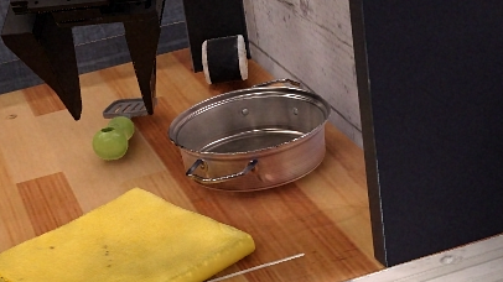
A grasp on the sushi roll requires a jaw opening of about 0.030m.
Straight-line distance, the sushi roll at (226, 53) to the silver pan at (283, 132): 0.105m.
